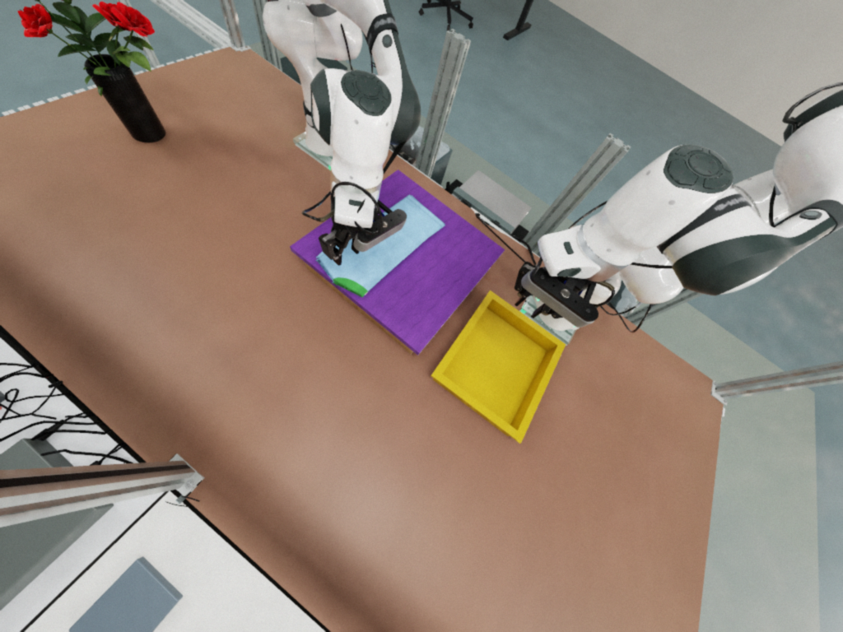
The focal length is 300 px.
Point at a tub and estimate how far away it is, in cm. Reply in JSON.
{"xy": [480, 374], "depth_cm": 88.4}
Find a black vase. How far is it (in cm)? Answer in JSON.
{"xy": [124, 81], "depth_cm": 82.6}
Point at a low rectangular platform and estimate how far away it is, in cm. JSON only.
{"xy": [403, 313], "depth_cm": 79.7}
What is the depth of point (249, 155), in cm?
103.9
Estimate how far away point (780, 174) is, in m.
0.434
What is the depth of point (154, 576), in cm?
56.3
